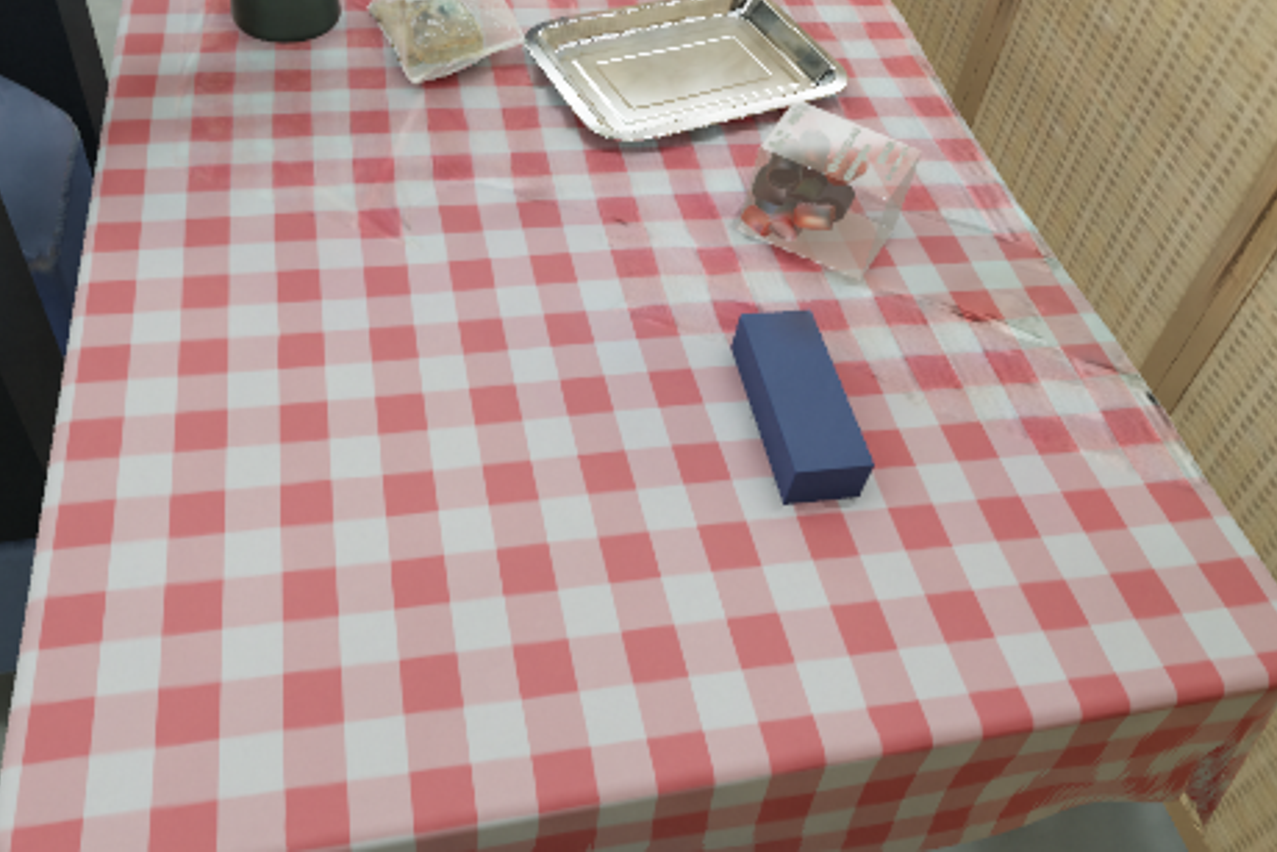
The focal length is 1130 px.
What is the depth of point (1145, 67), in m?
1.21
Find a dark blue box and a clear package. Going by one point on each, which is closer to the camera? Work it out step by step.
Dark blue box: at (795, 409), depth ≈ 69.9 cm
Clear package: at (831, 192), depth ≈ 80.2 cm
Depths: 69.9 < 80.2
Closer: dark blue box
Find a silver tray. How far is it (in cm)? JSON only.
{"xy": [700, 65], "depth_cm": 101.2}
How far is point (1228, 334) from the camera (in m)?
1.13
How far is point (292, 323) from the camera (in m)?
0.75
